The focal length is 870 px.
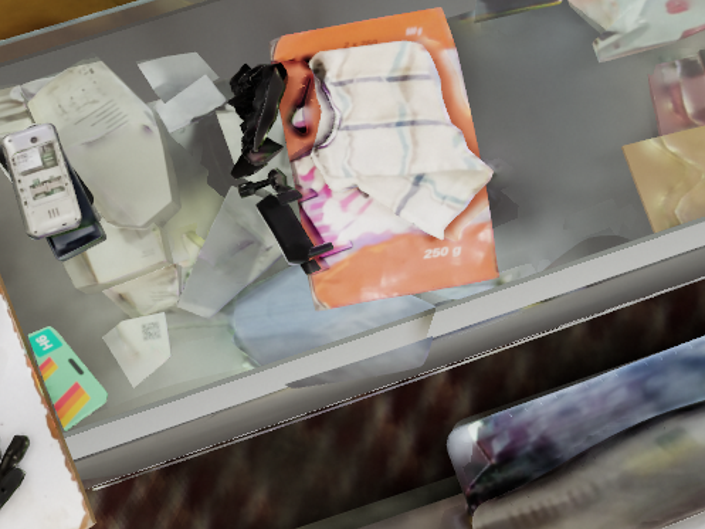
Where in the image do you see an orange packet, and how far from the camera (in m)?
(376, 271), 0.994 m

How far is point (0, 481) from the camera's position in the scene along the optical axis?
971mm

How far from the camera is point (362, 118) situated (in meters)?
1.013

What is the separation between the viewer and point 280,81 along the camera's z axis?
0.999 meters

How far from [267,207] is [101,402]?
28.6cm

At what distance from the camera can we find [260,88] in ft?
3.325

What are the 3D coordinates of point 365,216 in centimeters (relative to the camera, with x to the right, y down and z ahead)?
(1.5, -5.6, 101.1)

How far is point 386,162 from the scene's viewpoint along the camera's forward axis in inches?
39.59

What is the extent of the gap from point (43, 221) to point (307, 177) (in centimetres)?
29.4

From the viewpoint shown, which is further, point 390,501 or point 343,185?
point 390,501

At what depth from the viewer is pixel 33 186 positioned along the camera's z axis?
3.272 feet

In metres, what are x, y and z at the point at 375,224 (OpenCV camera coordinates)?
(0.027, -0.046, 1.008)

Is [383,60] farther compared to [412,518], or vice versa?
[412,518]

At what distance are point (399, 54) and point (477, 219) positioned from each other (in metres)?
0.213

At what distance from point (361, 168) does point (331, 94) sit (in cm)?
9.5

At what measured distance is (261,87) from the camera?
1.014m

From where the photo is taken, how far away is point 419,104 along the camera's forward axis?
100.9cm

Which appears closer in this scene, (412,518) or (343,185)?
(343,185)

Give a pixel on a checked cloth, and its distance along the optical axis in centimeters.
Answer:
(395, 112), 100.9 centimeters

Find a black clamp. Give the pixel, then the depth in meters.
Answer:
[280,224], 1.008 meters

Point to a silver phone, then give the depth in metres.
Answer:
(41, 170), 1.000 metres
